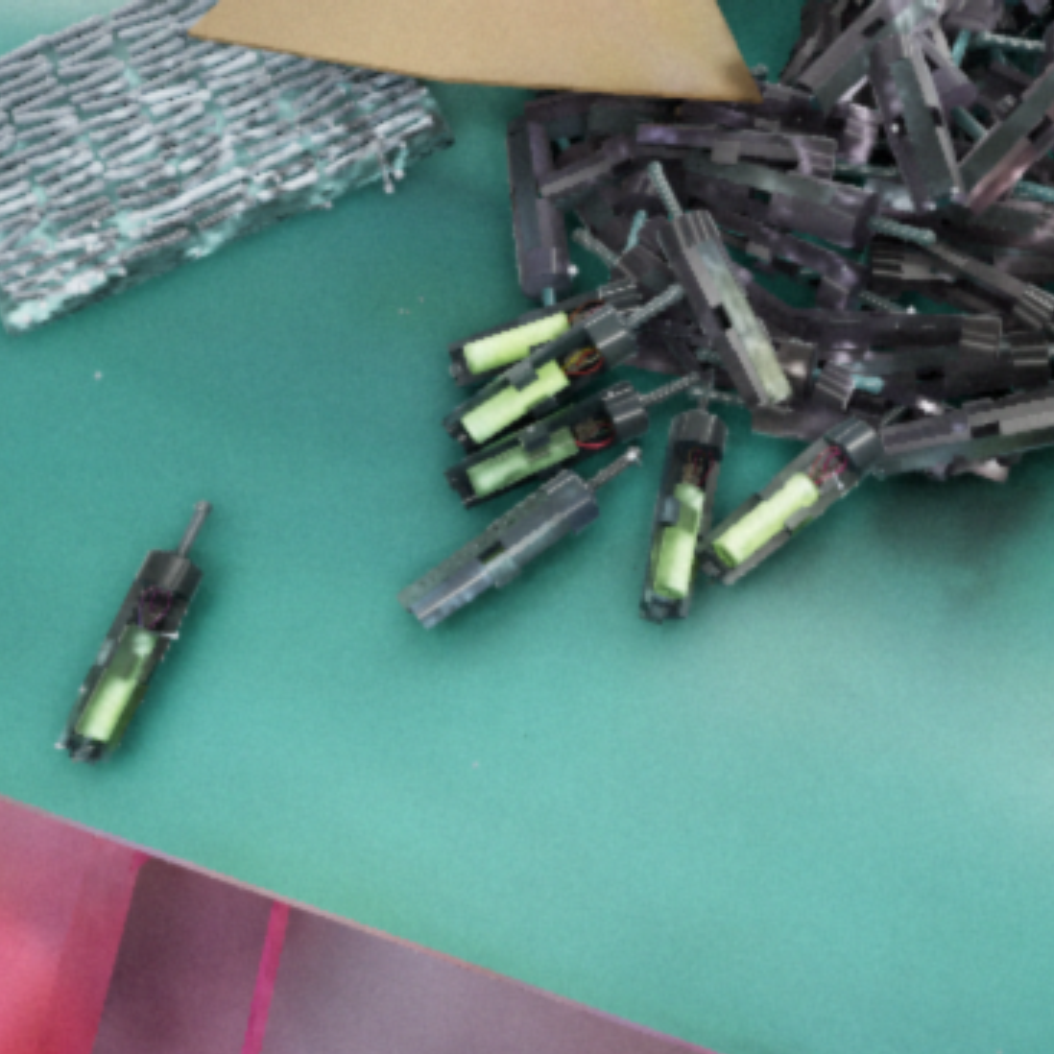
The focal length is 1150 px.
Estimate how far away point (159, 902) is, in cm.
123.0
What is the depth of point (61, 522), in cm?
56.4
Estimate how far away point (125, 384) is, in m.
0.593
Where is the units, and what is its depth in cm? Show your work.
Location: (848, 439)
Opposite edges: (699, 574), (874, 432)
Size in pixels = sqrt((874 - 699)^2 + (574 - 432)^2) = 225 px
Actual size ≈ 10.0 cm
Depth = focal length * actual size / size in pixels = 1150 * 10.0 / 225 = 51.1 cm
